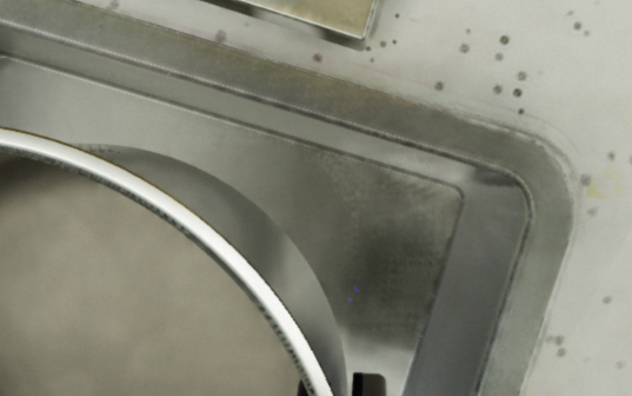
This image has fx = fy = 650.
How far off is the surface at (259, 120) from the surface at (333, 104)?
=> 0.057m
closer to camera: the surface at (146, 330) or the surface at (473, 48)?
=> the surface at (146, 330)
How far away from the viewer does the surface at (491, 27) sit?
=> 0.201m
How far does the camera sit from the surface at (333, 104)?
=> 0.204m
